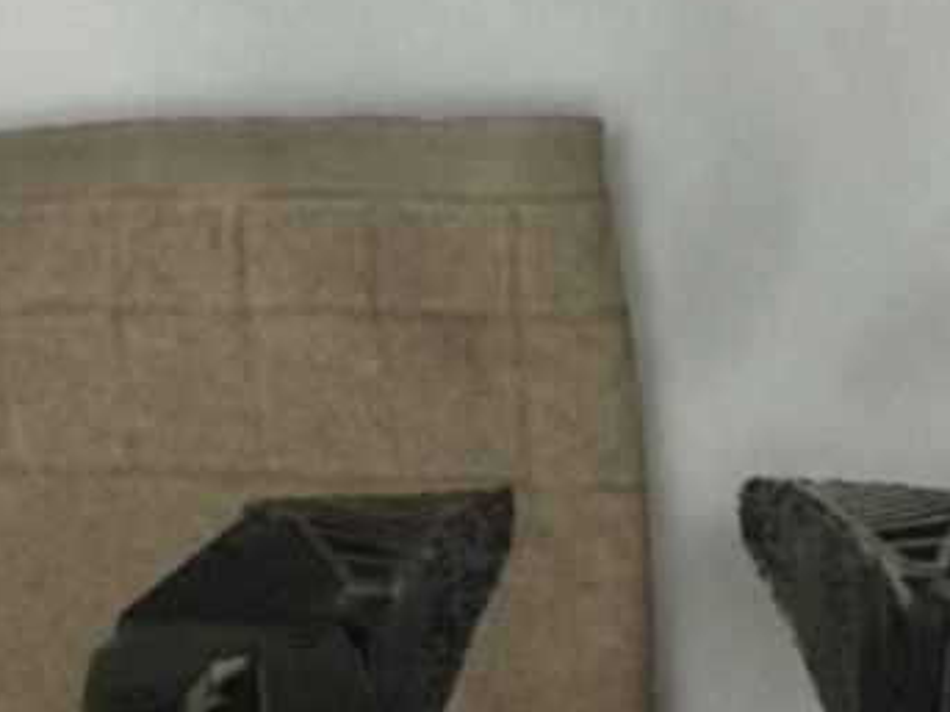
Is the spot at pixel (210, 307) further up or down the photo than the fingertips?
Up.

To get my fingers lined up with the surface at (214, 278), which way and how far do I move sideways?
Left: 85 millimeters.

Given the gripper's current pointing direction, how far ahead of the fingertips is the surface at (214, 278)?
27 millimeters.

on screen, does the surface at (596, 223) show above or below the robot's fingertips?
Above.

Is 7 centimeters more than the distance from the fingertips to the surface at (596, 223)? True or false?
True.

